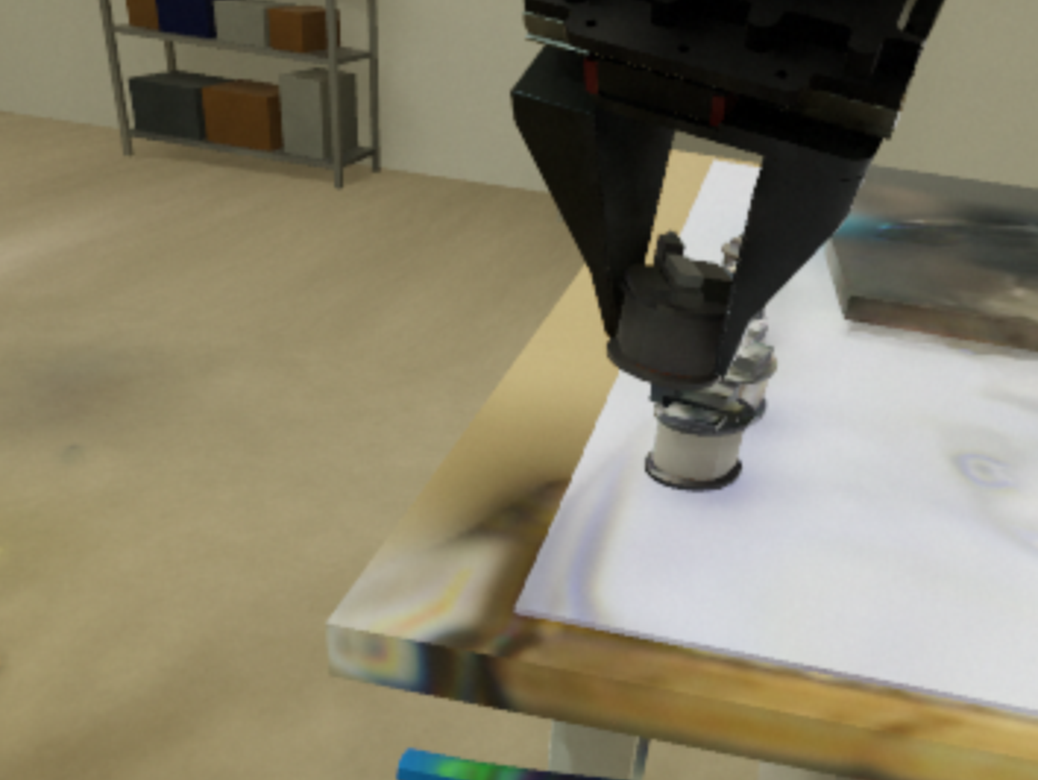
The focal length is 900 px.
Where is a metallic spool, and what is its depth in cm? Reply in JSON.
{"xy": [675, 303], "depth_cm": 23.9}
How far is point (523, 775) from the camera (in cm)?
27.7
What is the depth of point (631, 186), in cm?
23.0
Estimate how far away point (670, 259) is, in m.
0.249
